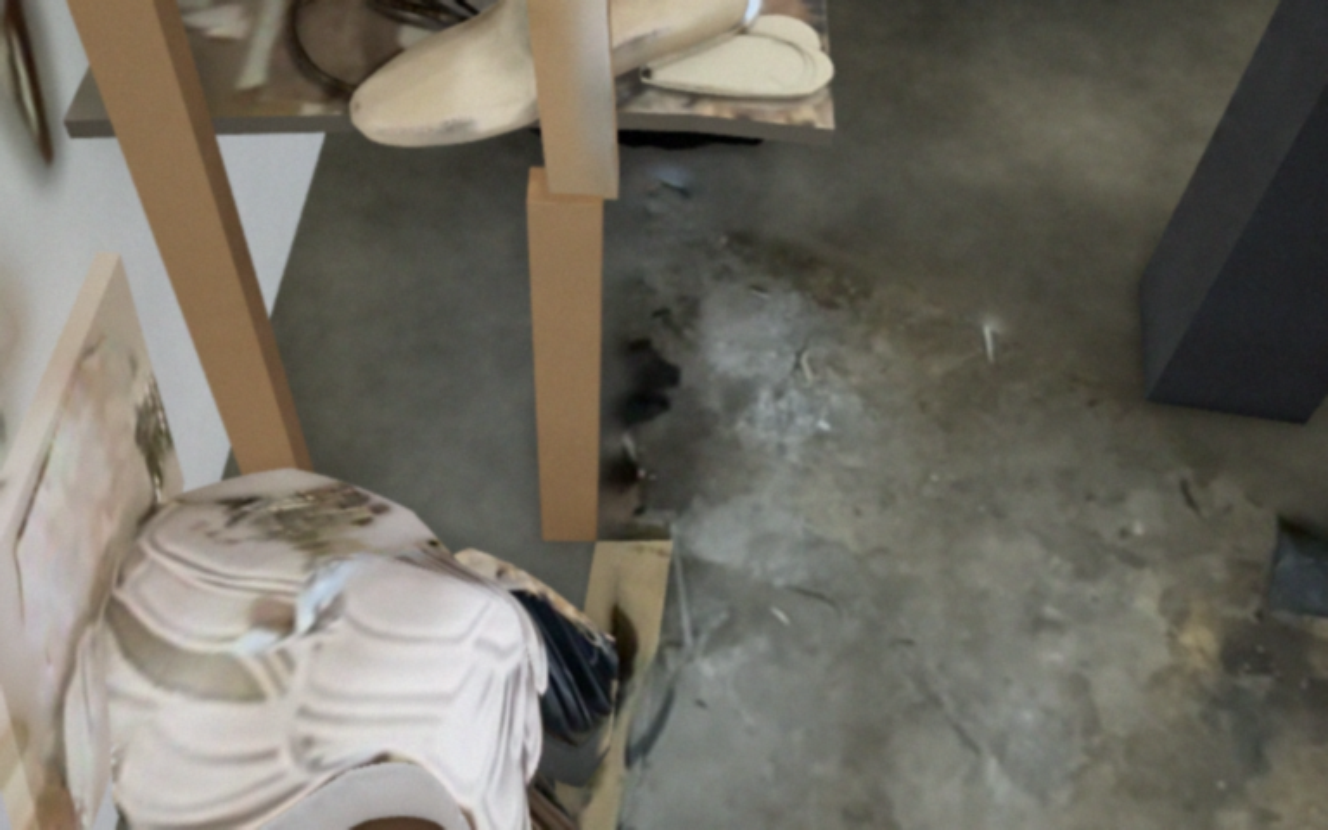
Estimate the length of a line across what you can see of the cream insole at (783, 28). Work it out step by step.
True size ≈ 4.4 cm
Opposite edges: (752, 22), (821, 36)
Apparent size = sqrt((821 - 752)^2 + (36 - 22)^2) = 70 px
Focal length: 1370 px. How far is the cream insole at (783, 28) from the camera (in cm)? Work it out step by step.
Distance from the camera = focal length * true size / apparent size = 1370 * 4.4 / 70 = 86.1 cm
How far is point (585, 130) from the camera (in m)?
0.776
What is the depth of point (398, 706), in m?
0.788
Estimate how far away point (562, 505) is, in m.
1.091
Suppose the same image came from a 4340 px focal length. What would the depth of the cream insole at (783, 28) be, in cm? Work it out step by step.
Distance from the camera = focal length * true size / apparent size = 4340 * 4.4 / 70 = 272.8 cm
